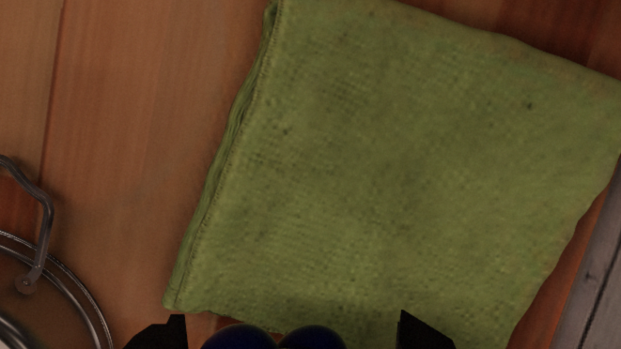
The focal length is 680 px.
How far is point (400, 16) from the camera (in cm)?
18.0
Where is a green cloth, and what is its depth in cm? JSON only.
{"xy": [470, 164], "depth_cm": 18.9}
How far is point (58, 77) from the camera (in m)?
0.191
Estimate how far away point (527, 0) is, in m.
0.190
